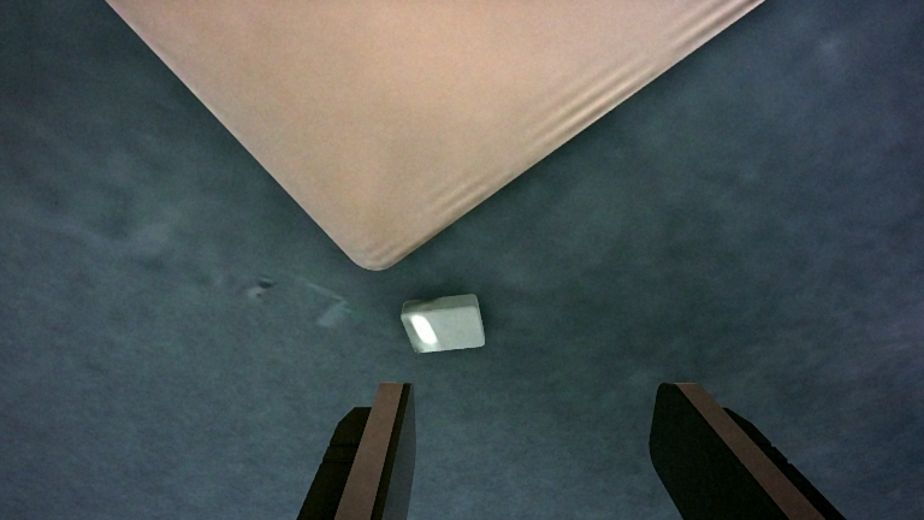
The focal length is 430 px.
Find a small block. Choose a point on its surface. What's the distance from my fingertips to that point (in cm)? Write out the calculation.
Where the fingertips would meet: pixel (536, 425), depth ≈ 9.4 cm
Small block: pixel (436, 317), depth ≈ 16.0 cm
Forward = object depth − fingertip depth = 16.0 − 9.4 = 6.6 cm
Right of the fingertips ≈ -2.6 cm
Down from the fingertips ≈ -1.5 cm
Distance = √(forward² + right² + down²) = √(6.6² + (-2.6)² + (-1.5)²) = 7.3 cm
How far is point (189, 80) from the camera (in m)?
0.118
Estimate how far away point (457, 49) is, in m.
0.114
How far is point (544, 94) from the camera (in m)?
0.120
